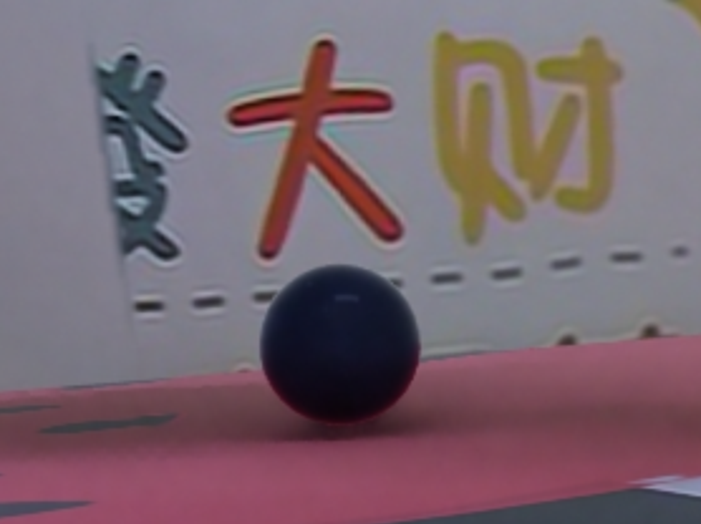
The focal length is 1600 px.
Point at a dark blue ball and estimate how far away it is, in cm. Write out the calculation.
Pixel: (321, 336)
Endpoints: (260, 343), (421, 343)
Span in pixels = 421 - 260 = 161 px
Physical span: about 3.4 cm
Depth = focal length * physical span / span in pixels = 1600 * 3.4 / 161 = 33.8 cm
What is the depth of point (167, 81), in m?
0.54
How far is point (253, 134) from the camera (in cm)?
54.1
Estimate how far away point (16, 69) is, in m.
0.54
